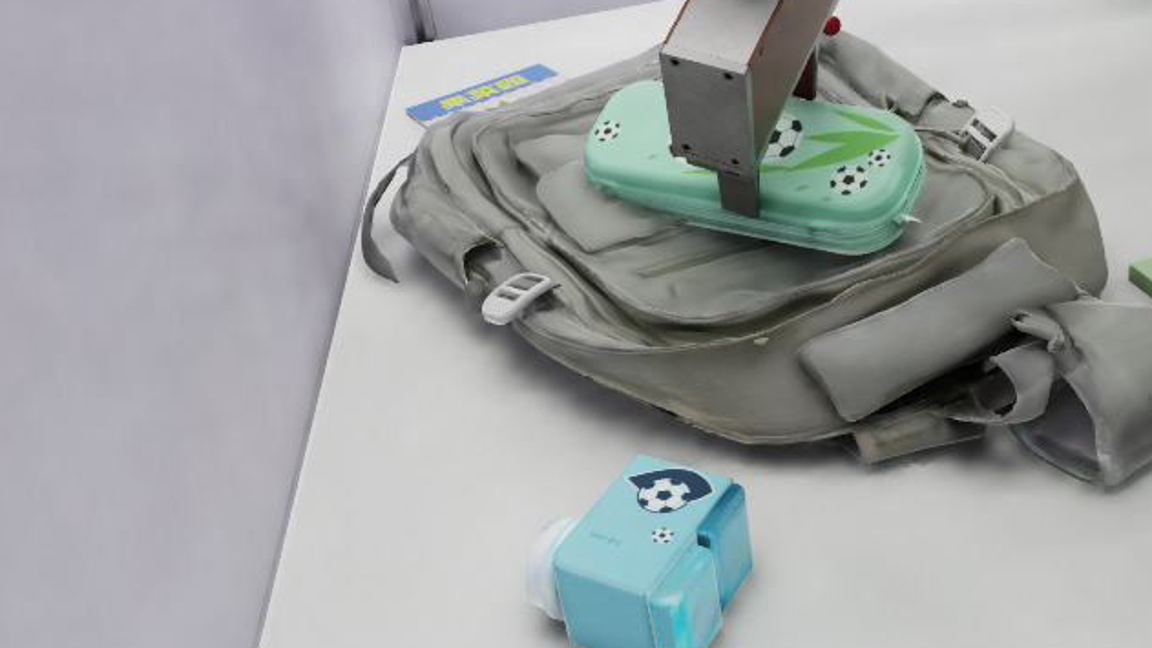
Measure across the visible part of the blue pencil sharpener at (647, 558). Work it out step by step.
Actual size ≈ 7.7 cm
Edges: (569, 516), (729, 602)
Apparent size = √((729 - 569)² + (602 - 516)²) = 182 px
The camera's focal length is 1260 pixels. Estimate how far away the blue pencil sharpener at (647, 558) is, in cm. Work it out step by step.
Distance = focal length × actual size / apparent size = 1260 × 7.7 / 182 = 53.3 cm
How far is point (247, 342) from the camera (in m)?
0.634
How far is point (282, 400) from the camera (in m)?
0.680
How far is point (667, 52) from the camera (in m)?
0.586
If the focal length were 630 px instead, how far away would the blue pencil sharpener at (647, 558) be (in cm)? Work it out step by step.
Distance = focal length × actual size / apparent size = 630 × 7.7 / 182 = 26.7 cm
